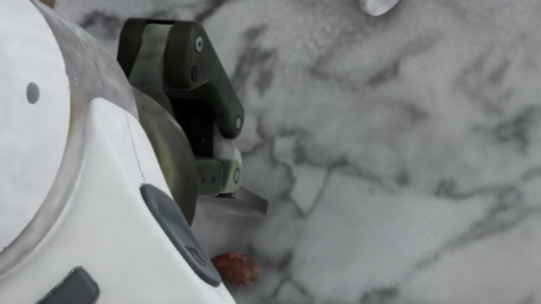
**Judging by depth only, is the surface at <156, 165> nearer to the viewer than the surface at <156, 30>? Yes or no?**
Yes

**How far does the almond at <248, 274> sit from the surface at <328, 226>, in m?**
0.035 m

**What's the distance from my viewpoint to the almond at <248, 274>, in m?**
0.645 m

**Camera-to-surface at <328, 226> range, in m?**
0.648 m

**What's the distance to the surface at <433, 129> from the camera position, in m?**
0.642 m

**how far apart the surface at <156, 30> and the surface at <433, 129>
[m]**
0.129 m

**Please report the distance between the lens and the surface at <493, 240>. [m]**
0.625 m

